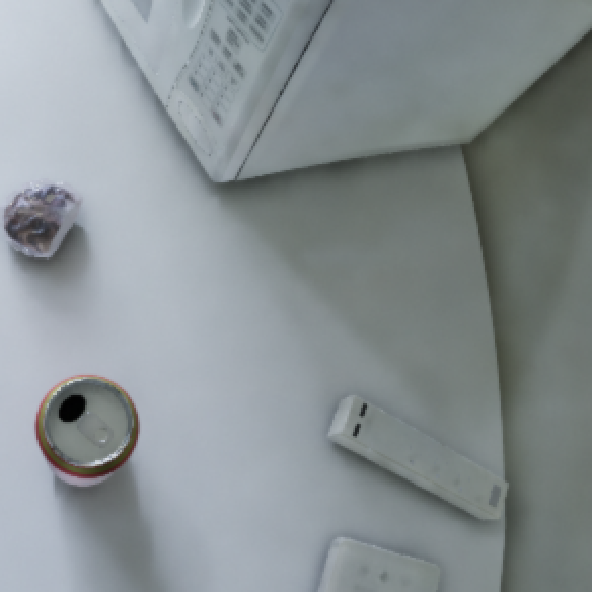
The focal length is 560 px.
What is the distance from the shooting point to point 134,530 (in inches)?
15.77

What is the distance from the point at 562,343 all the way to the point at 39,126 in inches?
22.19

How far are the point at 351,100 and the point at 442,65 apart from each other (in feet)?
0.313

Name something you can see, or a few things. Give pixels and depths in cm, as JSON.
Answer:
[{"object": "white power strip", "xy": [392, 440], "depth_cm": 48.9}, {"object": "red soda can", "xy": [84, 426], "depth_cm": 30.6}]

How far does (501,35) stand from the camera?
1.531 ft

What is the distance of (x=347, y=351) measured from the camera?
0.536 metres

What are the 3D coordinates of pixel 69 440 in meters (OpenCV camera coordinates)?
(-0.132, 0.083, 0.301)

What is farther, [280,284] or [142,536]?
[280,284]

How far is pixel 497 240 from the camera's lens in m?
0.658

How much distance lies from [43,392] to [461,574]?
17.16 inches

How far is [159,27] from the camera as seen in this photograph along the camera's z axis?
48.8 centimetres

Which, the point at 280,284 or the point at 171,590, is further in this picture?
the point at 280,284

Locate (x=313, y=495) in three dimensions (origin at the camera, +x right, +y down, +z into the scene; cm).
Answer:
(1.9, 17.3, 47.0)

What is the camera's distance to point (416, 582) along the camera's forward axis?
46.1cm

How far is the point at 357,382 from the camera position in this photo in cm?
52.8

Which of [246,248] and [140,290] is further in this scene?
[246,248]

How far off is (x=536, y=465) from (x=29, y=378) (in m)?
0.501

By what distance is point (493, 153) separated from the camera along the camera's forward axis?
678 mm
